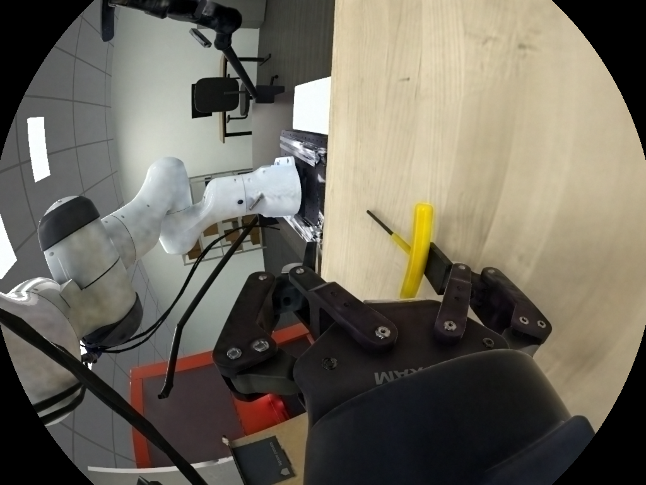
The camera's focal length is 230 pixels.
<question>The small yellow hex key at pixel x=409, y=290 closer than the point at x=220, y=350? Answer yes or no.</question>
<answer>No</answer>
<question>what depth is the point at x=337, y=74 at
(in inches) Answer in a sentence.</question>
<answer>The point at x=337, y=74 lies at roughly 9.3 in from the camera.</answer>
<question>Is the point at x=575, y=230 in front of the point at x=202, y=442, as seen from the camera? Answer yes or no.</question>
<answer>Yes</answer>
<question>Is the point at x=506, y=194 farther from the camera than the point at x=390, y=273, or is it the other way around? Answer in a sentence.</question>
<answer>Looking at the point at x=506, y=194 and the point at x=390, y=273, the one further back is the point at x=390, y=273.</answer>
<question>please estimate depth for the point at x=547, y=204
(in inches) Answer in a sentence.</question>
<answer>In camera coordinates, the point at x=547, y=204 has a depth of 3.5 in.</answer>
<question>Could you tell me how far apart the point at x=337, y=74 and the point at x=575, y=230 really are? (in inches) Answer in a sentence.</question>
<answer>The direct distance between the point at x=337, y=74 and the point at x=575, y=230 works out to 11.5 in.</answer>
